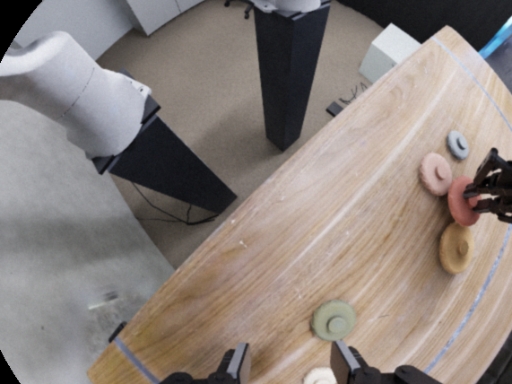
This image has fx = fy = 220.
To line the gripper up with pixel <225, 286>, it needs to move 0.084 m to the left.
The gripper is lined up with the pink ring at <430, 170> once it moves 0.246 m to the right and 0.179 m up.
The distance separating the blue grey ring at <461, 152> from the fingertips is 0.439 m.
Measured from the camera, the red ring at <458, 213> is 0.256 m away.
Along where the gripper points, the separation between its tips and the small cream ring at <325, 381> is 0.149 m.
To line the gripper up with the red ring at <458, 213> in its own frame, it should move 0.273 m to the right and 0.103 m up.
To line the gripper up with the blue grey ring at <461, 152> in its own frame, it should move 0.342 m to the right and 0.223 m up.
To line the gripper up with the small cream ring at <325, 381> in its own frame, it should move 0.062 m to the right and 0.147 m down.
